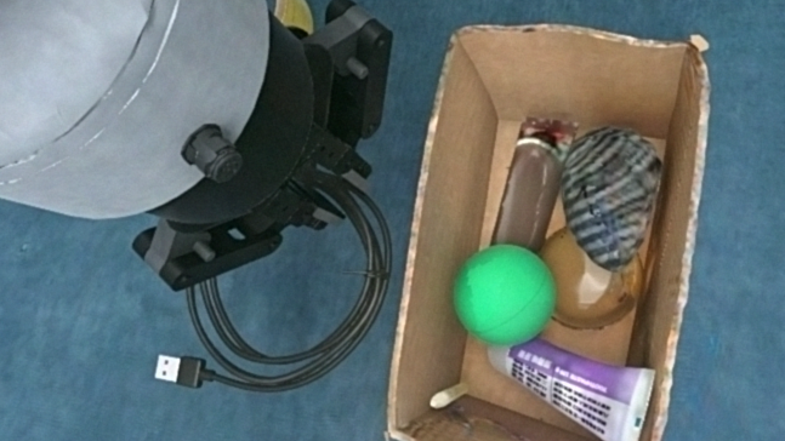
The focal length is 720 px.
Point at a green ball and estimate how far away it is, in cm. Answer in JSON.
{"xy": [510, 284], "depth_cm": 43.4}
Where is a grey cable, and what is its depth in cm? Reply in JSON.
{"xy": [330, 183], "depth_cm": 35.0}
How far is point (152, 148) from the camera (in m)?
0.156
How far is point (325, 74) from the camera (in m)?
0.252
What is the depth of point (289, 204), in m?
0.284
